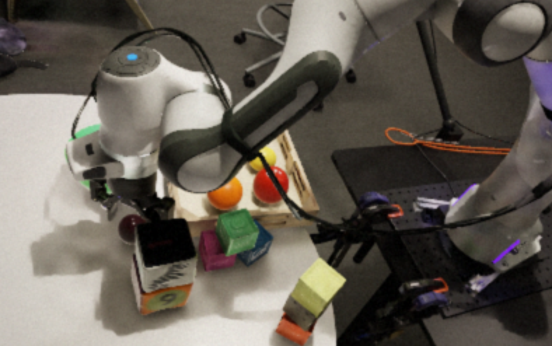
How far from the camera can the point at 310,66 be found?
50.7cm

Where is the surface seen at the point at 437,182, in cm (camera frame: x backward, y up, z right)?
(-111.3, -2.4, 40.1)

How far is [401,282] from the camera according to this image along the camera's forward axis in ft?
2.924

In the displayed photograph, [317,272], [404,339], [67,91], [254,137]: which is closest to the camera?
[254,137]

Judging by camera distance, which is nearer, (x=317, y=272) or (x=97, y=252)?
(x=317, y=272)

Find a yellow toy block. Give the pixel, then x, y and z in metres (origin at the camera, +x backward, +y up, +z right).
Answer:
(314, 287), at (-0.671, -0.170, 0.057)

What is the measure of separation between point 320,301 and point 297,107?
12.04 inches

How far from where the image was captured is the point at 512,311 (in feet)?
2.964

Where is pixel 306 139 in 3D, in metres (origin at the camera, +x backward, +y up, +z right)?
(-2.282, 0.169, 0.152)

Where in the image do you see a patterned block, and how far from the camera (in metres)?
(157,300), 0.721 metres

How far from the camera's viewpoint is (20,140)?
0.930 m

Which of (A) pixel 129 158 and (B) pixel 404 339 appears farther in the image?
(B) pixel 404 339

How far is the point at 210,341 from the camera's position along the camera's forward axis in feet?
2.443

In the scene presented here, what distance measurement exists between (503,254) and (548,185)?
9.79 inches

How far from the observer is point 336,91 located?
2.630 meters

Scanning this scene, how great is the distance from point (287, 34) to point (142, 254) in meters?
0.362

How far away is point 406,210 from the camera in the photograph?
1.006 meters

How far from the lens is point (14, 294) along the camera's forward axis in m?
0.725

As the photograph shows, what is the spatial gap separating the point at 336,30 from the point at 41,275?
2.004ft
